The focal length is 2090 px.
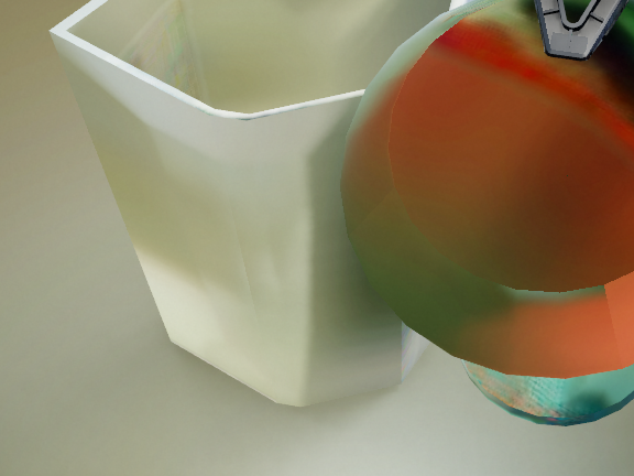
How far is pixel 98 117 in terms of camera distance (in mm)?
1125

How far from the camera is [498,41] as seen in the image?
2.338 ft

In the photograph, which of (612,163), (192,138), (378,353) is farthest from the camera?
(378,353)

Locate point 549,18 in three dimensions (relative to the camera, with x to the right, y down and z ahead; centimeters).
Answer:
(7.9, -7.5, 71.0)

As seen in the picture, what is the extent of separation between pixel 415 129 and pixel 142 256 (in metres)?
0.556

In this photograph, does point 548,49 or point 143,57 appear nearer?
point 548,49

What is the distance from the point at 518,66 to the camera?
706mm

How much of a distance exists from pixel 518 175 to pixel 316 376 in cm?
58.8

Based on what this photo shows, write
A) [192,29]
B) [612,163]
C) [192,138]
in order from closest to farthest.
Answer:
[612,163], [192,138], [192,29]

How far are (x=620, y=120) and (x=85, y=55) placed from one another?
17.51 inches

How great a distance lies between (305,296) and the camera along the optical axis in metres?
1.186

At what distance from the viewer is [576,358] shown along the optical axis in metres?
0.695

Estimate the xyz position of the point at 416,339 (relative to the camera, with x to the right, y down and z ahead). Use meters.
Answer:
(0.061, 0.062, 1.281)

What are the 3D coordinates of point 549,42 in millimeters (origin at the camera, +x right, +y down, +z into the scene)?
(79, -66, 707)

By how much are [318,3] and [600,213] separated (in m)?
0.482

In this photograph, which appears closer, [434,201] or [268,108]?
[434,201]

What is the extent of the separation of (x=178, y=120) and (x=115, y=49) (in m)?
0.073

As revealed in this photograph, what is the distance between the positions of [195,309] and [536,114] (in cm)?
58.7

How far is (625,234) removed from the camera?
2.238 feet

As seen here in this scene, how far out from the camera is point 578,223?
2.243 ft

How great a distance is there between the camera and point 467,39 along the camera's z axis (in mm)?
716

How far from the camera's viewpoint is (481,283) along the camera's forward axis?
2.251 ft

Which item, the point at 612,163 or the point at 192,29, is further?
the point at 192,29
